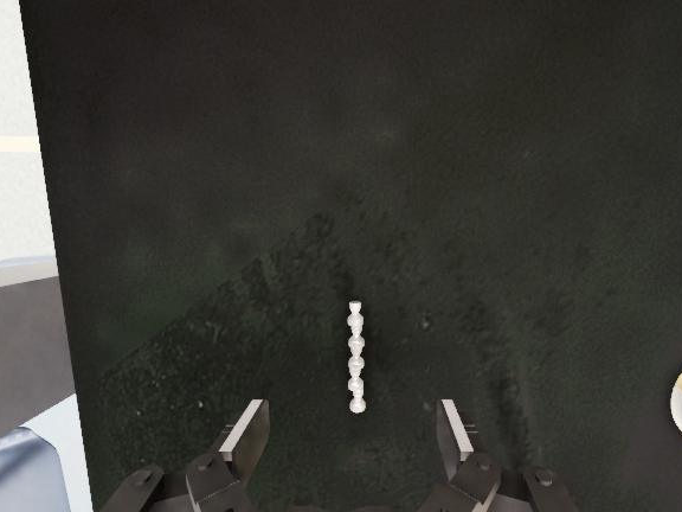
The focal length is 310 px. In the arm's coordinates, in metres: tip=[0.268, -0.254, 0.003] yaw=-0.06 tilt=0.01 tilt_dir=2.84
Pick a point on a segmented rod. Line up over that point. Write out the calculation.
Segmented rod: pixel (356, 339)
Where the gripper would land: (359, 360)
Gap right in the picture ≈ -0.002 m
Gap up in the picture ≈ 0.016 m
Picture right, in the arm's axes = (cos(yaw), sin(yaw)) = (cos(-0.06), sin(-0.06)) = (0.998, -0.060)
Picture up, in the arm's axes = (-sin(yaw), cos(yaw)) = (0.060, 0.998)
Move = gap right * picture right + gap up * picture up = -0.002 * (0.998, -0.060) + 0.016 * (0.060, 0.998) = (-0.001, 0.016) m
Goal = tip + move = (0.268, -0.254) + (-0.001, 0.016) = (0.267, -0.238) m
Distance to move = sqrt((-0.001)^2 + 0.016^2) = 0.016 m
Lined up already (within 0.02 m)? 0.016 < 0.02, so yes
